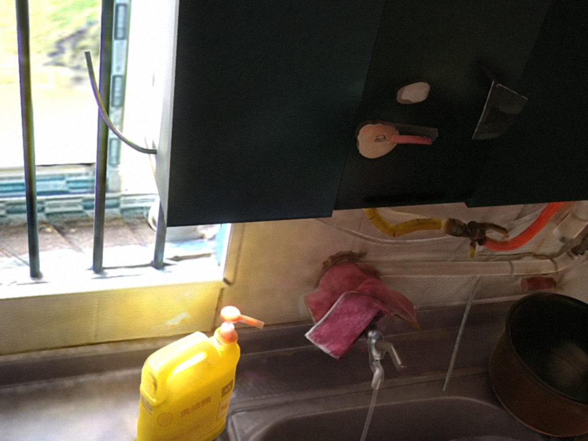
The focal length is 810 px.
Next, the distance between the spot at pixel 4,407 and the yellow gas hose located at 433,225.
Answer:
roughly 69.1 cm
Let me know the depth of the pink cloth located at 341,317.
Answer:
The pink cloth located at 341,317 sits about 119.3 cm away.
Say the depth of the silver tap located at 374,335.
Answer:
About 118.1 cm from the camera.
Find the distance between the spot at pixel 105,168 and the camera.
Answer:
About 105.9 cm.
